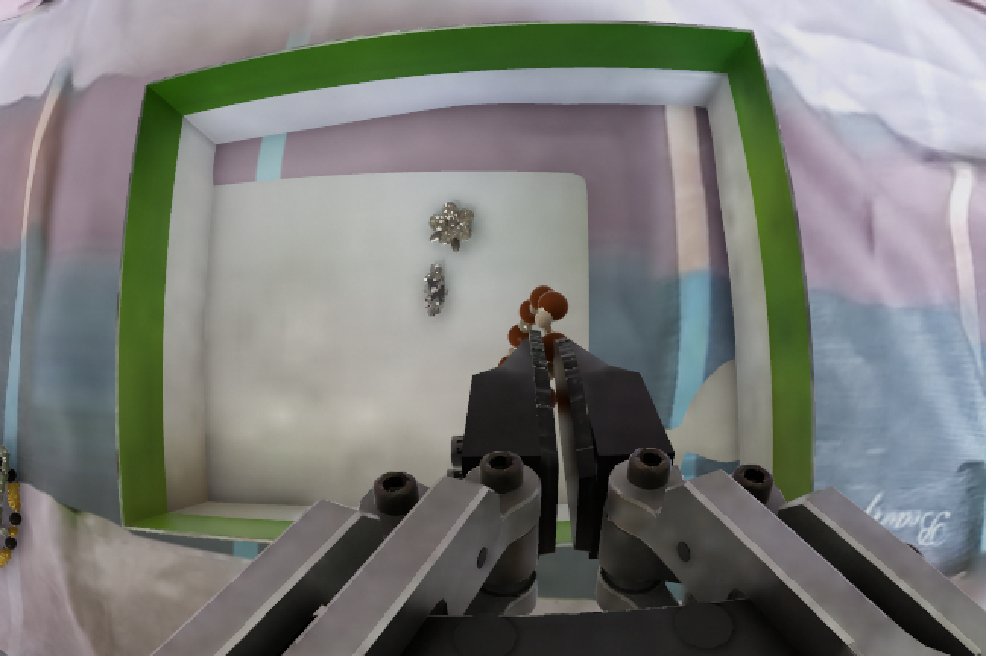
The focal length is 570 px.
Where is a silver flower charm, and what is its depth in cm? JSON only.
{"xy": [458, 220], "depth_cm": 26.2}
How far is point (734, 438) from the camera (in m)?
0.251
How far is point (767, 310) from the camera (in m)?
0.215
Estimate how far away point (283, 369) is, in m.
0.272
